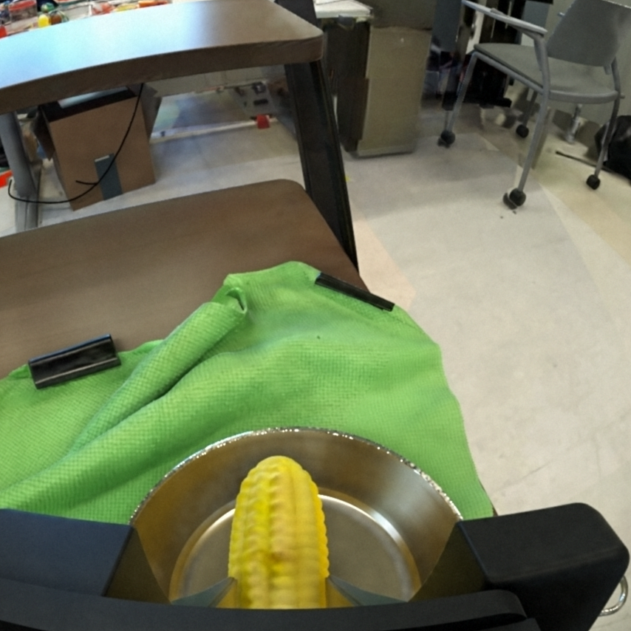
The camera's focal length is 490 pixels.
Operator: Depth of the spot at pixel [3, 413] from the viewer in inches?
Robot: 8.5 inches
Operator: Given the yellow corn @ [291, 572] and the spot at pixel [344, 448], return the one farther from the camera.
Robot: The spot at pixel [344, 448]
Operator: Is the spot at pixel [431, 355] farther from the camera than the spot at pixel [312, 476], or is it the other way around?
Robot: The spot at pixel [431, 355]
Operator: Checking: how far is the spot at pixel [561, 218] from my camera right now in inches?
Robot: 64.7 inches
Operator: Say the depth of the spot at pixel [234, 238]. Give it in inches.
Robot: 12.7 inches
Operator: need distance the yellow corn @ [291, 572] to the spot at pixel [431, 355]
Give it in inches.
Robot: 6.1 inches
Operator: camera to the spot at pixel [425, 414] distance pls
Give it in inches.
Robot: 9.3 inches
